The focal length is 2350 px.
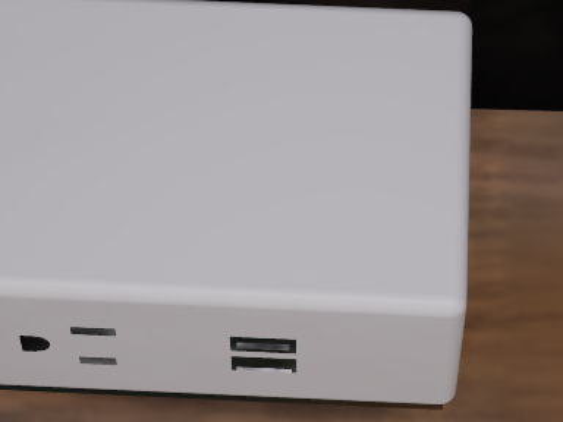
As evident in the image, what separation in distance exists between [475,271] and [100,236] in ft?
0.304

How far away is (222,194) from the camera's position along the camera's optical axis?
465 millimetres

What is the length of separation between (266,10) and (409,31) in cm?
3.0

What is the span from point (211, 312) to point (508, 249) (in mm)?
84

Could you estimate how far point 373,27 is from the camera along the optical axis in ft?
1.592

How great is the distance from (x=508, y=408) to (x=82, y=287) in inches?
3.88

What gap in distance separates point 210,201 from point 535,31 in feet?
0.385

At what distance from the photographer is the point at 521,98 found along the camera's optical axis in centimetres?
57.5

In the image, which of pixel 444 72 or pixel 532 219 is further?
pixel 532 219

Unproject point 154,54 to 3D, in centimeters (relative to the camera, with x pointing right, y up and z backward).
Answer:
(-2.6, 3.2, -48.2)

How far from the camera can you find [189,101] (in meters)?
0.476

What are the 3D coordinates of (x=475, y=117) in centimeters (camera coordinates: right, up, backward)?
(4.4, 2.1, -52.9)

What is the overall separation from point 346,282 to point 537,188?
3.19 inches

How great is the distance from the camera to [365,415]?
1.622 feet

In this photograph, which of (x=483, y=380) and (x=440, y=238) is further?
(x=483, y=380)

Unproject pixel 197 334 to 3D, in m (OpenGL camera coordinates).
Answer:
(-0.017, -0.025, -0.467)

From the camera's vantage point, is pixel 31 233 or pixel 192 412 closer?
pixel 31 233

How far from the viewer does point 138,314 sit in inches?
18.13

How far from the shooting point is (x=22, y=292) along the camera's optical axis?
45.6 centimetres

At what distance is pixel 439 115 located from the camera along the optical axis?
0.474 m

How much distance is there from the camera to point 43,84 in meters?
0.479
